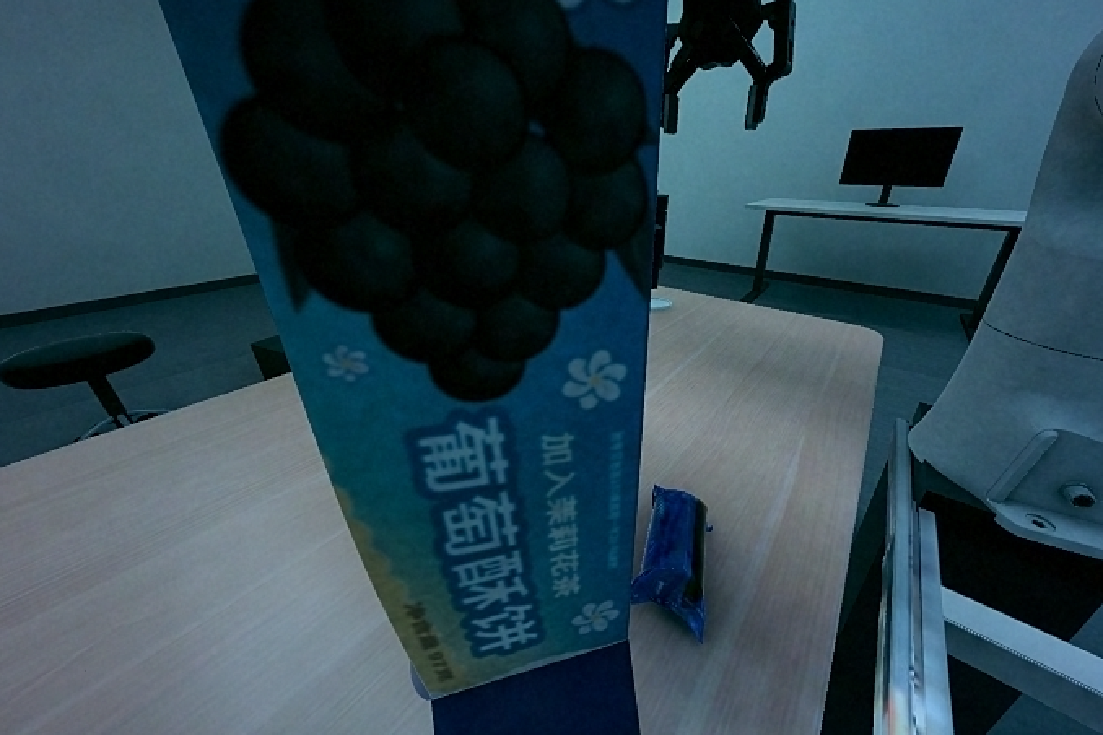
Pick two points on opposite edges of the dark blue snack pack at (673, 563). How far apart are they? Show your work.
Actual size ≈ 4.2 cm
Endpoints: (642, 558), (704, 568)
Apparent size = √((704 - 642)² + (568 - 558)²) = 63 px
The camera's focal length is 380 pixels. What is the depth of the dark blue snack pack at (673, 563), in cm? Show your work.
Depth = focal length · actual size / apparent size = 380 · 4.2 / 63 = 25.3 cm
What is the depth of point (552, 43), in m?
0.05
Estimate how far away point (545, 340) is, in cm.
6.3
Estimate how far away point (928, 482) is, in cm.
34.6
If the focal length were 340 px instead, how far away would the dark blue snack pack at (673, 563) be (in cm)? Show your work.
Depth = focal length · actual size / apparent size = 340 · 4.2 / 63 = 22.7 cm
